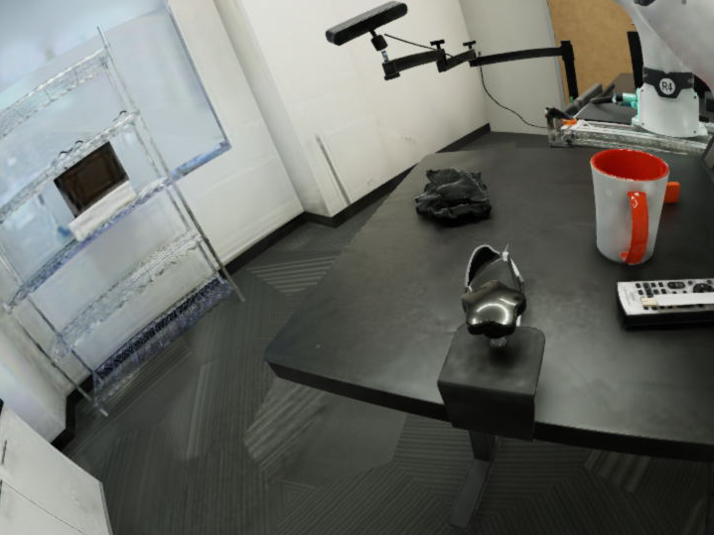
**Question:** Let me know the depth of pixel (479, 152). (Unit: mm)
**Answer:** Approx. 736 mm.

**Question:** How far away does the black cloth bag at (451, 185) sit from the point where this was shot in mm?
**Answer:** Approx. 545 mm.

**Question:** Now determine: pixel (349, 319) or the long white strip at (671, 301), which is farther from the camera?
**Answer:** Pixel (349, 319).

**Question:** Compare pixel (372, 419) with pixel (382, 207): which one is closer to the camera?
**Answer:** Pixel (382, 207).

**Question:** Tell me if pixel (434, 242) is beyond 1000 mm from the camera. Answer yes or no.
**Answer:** No.

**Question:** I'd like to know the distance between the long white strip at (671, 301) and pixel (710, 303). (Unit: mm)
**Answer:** Approx. 43 mm.

